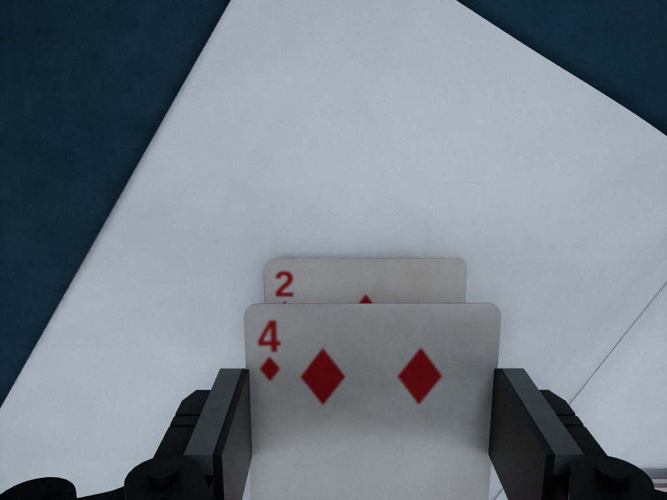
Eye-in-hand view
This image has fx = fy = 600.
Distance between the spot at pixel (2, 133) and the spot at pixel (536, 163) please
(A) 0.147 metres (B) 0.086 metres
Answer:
A
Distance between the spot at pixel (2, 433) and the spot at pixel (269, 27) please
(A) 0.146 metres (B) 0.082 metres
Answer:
A
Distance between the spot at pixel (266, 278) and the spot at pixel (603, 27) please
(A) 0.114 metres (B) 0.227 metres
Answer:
A
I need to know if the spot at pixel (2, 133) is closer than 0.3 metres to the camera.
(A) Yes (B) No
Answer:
A
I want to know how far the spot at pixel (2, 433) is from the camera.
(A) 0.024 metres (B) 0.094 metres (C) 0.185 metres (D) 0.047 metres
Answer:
C
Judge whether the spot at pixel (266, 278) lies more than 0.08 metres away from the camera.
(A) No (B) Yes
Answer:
B
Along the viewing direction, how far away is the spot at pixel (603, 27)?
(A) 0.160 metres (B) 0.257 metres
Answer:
A
